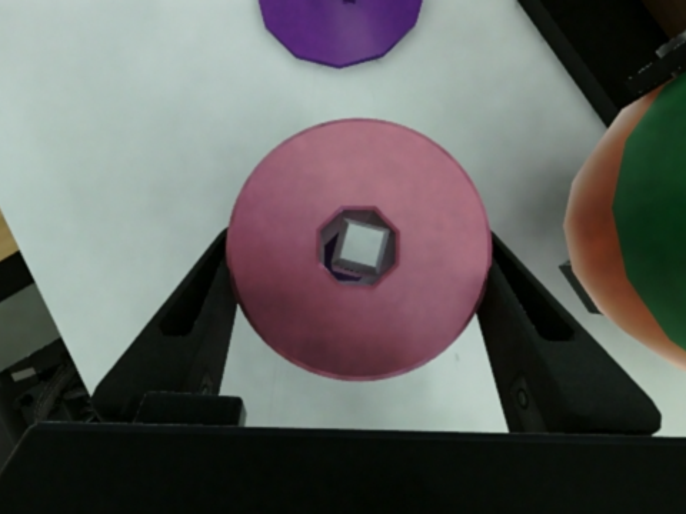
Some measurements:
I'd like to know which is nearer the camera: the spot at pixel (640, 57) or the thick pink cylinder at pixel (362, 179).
thick pink cylinder at pixel (362, 179)

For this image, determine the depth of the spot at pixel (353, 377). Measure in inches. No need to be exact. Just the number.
4

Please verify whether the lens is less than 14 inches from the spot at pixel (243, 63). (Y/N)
Y

